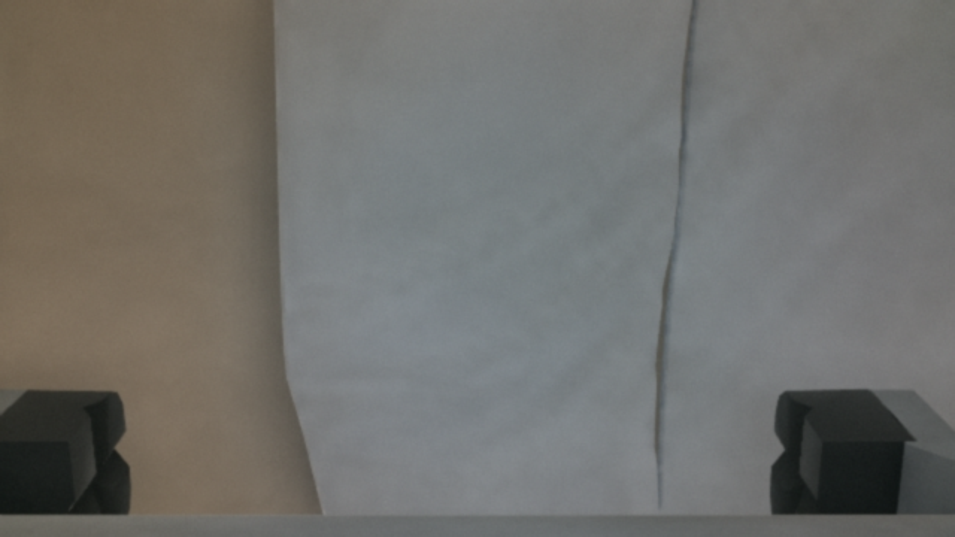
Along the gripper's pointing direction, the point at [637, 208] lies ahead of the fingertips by 5.3 centimetres.
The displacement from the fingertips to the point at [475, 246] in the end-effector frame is 0.3 centimetres right, 1.2 centimetres up and 4.7 centimetres forward.
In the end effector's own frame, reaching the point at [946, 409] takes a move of 8.6 centimetres right, 2.2 centimetres down and 6.3 centimetres forward.
